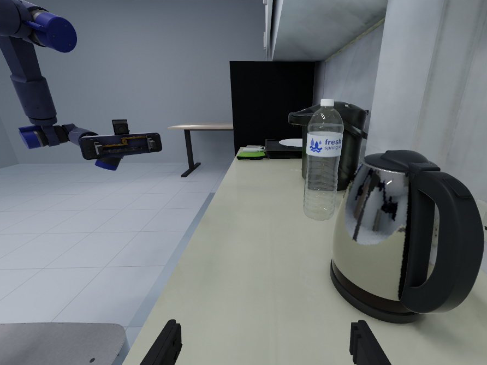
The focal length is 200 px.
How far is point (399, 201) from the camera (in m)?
0.259
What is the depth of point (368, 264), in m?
0.284
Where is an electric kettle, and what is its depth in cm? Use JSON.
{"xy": [383, 235], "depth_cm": 26.8}
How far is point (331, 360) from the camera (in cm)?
25.5
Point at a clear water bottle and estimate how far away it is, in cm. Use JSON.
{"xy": [327, 118], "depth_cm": 47.1}
